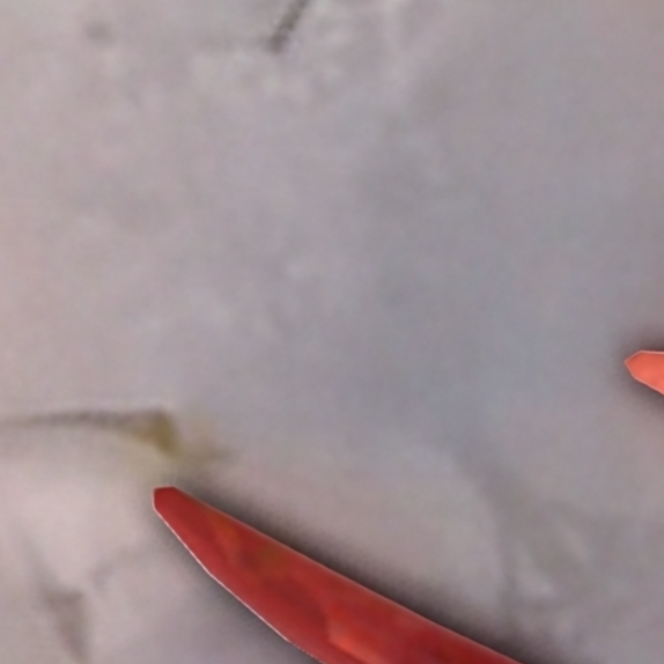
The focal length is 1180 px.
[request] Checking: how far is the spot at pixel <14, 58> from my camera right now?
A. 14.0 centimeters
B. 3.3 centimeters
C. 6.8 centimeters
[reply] A. 14.0 centimeters
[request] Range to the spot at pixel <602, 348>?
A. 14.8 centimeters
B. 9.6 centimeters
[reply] A. 14.8 centimeters
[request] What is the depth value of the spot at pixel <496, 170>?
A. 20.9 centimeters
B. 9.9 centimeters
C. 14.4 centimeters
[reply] C. 14.4 centimeters
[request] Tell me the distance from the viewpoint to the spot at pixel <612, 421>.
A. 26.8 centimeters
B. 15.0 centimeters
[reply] B. 15.0 centimeters
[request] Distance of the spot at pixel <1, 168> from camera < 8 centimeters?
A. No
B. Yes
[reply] A. No
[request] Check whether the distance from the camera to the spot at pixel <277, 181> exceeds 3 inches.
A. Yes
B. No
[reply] A. Yes
